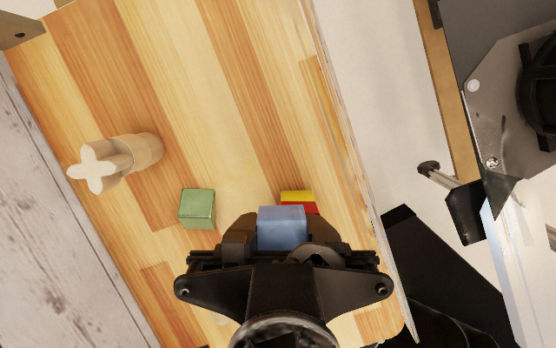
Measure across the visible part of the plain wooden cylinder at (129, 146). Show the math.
Real size ≈ 2.7 cm
Opposite edges: (124, 134), (138, 169)
Apparent size = √((138 - 124)² + (169 - 134)²) = 38 px
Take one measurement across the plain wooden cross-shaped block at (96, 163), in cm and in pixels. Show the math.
Real size ≈ 3.4 cm
Opposite edges: (79, 152), (120, 180)
Apparent size = √((120 - 79)² + (180 - 152)²) = 50 px
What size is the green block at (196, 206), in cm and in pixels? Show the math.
Real size ≈ 3.8 cm
Opposite edges: (196, 187), (196, 228)
Apparent size = 228 - 187 = 41 px
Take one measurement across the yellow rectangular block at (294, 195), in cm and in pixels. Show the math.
Real size ≈ 2.9 cm
Opposite edges: (280, 195), (313, 195)
Apparent size = 313 - 280 = 33 px
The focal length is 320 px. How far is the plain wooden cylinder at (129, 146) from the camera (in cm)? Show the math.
Distance = focal length · real size / apparent size = 320 · 2.7 / 38 = 22.7 cm
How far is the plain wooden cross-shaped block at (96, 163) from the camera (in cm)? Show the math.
Distance = focal length · real size / apparent size = 320 · 3.4 / 50 = 21.8 cm
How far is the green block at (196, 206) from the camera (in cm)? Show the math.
Distance = focal length · real size / apparent size = 320 · 3.8 / 41 = 29.7 cm
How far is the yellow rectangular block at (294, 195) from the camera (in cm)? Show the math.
Distance = focal length · real size / apparent size = 320 · 2.9 / 33 = 28.1 cm
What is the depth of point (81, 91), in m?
0.272
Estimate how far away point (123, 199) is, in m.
0.296
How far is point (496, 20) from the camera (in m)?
0.237
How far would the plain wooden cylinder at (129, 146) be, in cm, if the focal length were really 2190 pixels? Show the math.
Distance = focal length · real size / apparent size = 2190 · 2.7 / 38 = 155.6 cm
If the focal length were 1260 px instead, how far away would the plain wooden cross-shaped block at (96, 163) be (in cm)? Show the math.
Distance = focal length · real size / apparent size = 1260 · 3.4 / 50 = 85.7 cm
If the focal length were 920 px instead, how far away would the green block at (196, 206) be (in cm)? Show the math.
Distance = focal length · real size / apparent size = 920 · 3.8 / 41 = 85.3 cm
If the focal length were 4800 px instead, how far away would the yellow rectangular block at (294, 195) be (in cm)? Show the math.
Distance = focal length · real size / apparent size = 4800 · 2.9 / 33 = 421.8 cm
